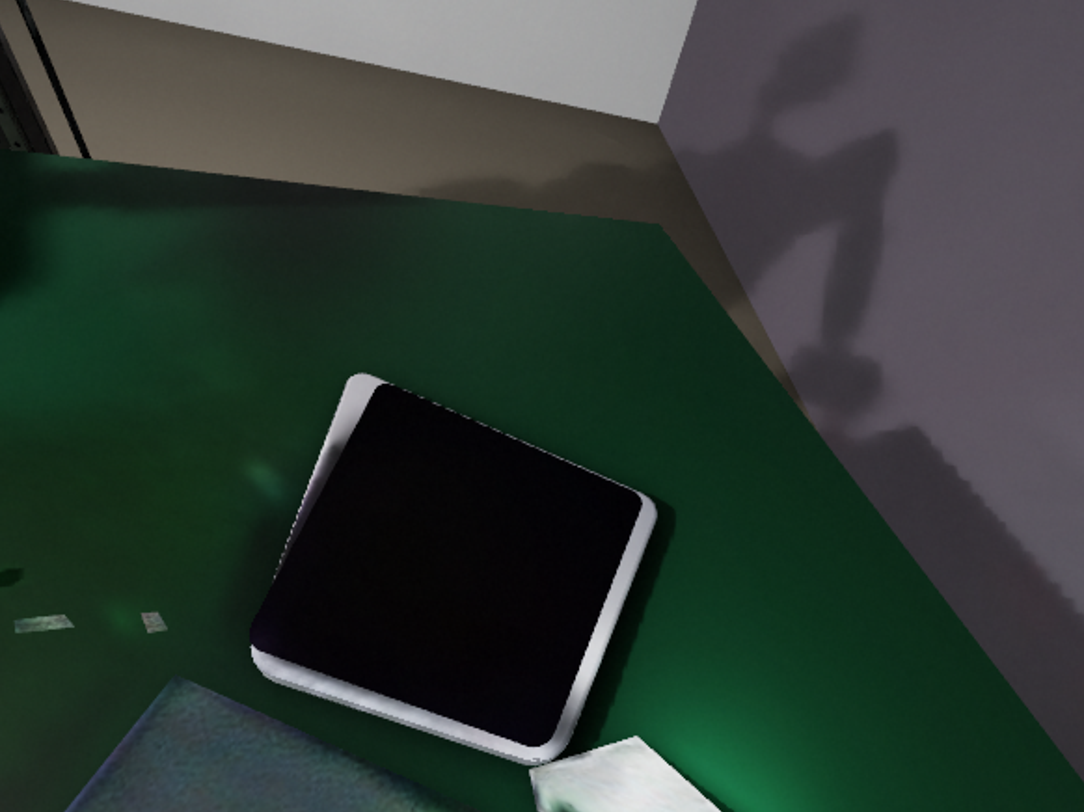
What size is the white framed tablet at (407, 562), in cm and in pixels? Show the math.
Actual size ~ 13.2 cm
Edge pixels: (296, 518), (608, 641)
Size in pixels = sqrt((608 - 296)**2 + (641 - 518)**2) = 335 px
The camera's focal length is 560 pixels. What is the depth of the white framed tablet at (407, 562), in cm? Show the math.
Distance from the camera = focal length * actual size / size in pixels = 560 * 13.2 / 335 = 22.1 cm
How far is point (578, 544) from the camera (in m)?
0.240
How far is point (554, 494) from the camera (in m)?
0.254
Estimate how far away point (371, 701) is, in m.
0.186
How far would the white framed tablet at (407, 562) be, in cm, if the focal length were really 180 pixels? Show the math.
Distance from the camera = focal length * actual size / size in pixels = 180 * 13.2 / 335 = 7.1 cm
